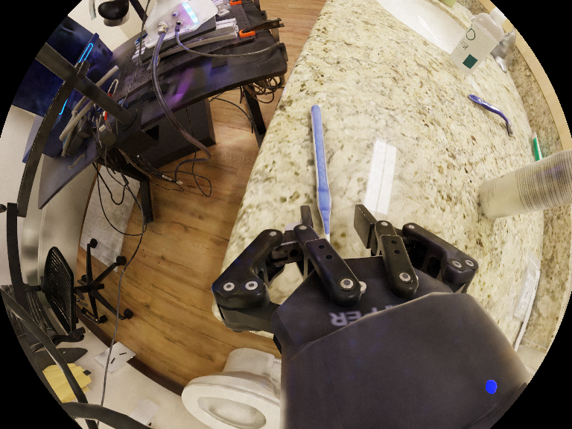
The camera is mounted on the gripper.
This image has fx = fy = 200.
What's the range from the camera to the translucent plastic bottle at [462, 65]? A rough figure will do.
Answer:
Along the camera's viewing axis, the translucent plastic bottle at [462, 65] is 20 centimetres out.
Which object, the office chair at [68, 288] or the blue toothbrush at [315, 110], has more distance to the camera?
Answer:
For the office chair at [68, 288] versus the blue toothbrush at [315, 110], the deeper object is the office chair.
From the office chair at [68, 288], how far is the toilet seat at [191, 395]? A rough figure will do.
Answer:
The real-world distance between the office chair at [68, 288] and the toilet seat at [191, 395] is approximately 83 centimetres.
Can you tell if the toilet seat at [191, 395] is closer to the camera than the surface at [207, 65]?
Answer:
no
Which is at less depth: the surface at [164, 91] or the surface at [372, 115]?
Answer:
Of the surface at [164, 91] and the surface at [372, 115], the camera is closer to the surface at [372, 115].
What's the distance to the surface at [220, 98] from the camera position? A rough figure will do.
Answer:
The surface at [220, 98] has a depth from the camera of 115 centimetres.
